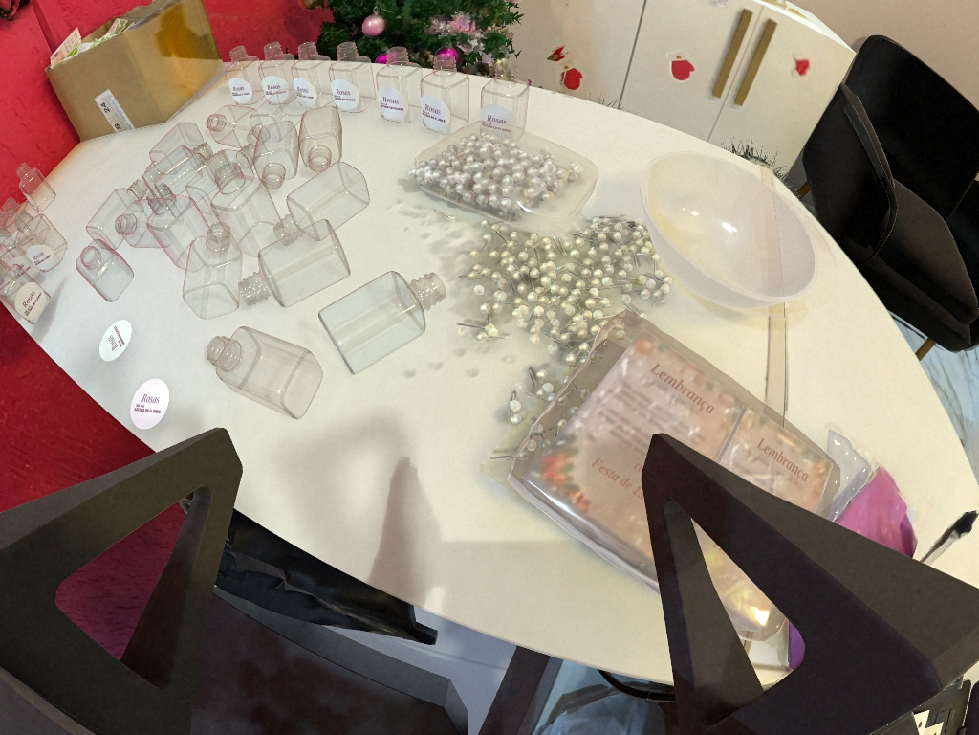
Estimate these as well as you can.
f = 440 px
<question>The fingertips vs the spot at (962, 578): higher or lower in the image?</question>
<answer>Higher</answer>
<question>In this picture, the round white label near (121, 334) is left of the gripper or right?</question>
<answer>Left</answer>
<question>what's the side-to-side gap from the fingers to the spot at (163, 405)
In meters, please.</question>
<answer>Left: 0.162 m</answer>
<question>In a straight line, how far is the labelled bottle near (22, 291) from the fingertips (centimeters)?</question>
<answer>35.6 cm</answer>
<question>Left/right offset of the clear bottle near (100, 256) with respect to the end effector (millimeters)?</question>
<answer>Left: 243 mm</answer>
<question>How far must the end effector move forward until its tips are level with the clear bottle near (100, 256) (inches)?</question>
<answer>5.5 in</answer>
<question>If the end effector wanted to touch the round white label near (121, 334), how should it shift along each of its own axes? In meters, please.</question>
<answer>Left: 0.219 m, down: 0.022 m and forward: 0.117 m</answer>
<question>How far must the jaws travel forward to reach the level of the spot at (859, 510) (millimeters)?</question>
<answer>30 mm</answer>
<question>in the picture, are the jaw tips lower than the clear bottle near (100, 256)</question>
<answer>Yes</answer>
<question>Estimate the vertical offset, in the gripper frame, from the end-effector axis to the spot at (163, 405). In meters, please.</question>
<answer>Down: 0.048 m</answer>
